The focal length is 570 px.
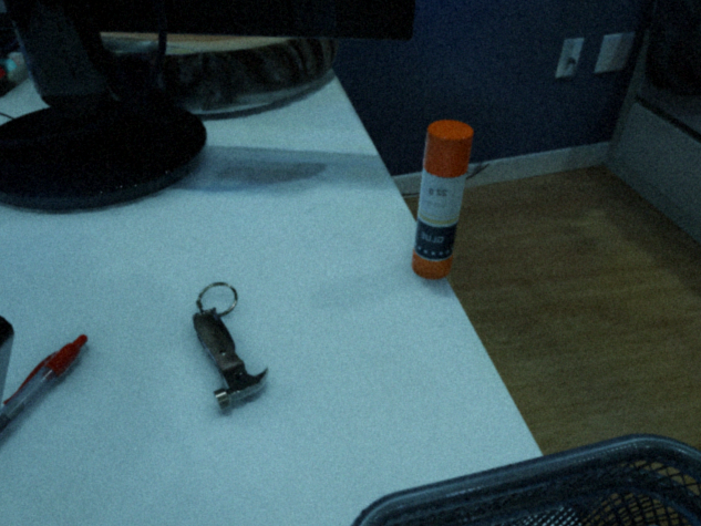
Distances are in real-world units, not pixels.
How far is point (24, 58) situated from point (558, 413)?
44.75 inches

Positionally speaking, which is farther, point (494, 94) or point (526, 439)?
point (494, 94)

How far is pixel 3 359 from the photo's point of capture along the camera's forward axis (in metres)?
0.143

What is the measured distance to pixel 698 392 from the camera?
1271 millimetres

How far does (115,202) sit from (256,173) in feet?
0.394

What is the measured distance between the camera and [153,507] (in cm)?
25.8

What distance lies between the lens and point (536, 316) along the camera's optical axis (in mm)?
1449

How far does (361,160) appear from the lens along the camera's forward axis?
0.526 metres

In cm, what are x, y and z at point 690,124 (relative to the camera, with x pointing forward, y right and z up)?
(169.4, 97.6, 39.8)

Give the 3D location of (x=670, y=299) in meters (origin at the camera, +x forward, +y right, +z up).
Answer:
(1.513, 0.822, -0.094)

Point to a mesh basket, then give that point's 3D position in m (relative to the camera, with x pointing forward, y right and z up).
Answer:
(678,499), at (0.150, 0.083, -0.060)

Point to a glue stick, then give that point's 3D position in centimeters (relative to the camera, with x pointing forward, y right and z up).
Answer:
[447, 195], at (35.1, 5.9, 4.1)

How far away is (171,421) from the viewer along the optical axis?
0.968 feet

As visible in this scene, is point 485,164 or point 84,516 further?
point 485,164

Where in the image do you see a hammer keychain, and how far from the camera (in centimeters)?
(209,319), 33.6 centimeters

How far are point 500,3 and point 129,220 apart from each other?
1.463 meters

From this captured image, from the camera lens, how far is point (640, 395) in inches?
49.56

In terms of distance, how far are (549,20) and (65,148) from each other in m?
1.565

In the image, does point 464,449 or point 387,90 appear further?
point 387,90

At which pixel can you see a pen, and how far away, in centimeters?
[49, 364], 30.8 centimeters

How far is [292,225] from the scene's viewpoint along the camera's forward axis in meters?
0.440
